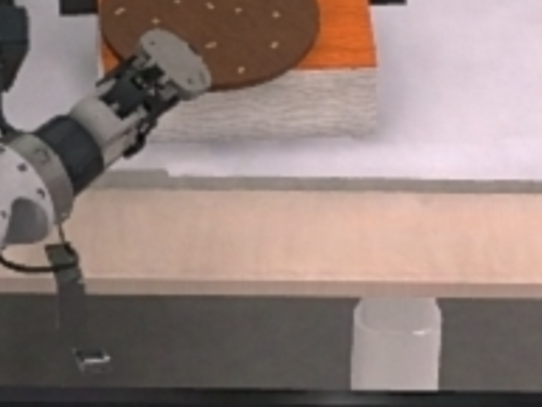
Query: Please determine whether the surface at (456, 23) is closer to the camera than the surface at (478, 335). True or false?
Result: true
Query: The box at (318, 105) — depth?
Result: approx. 364 cm
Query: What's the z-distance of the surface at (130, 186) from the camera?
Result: approx. 364 cm
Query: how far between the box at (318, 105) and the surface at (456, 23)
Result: approx. 18 cm
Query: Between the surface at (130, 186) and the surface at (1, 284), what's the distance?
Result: approx. 14 cm
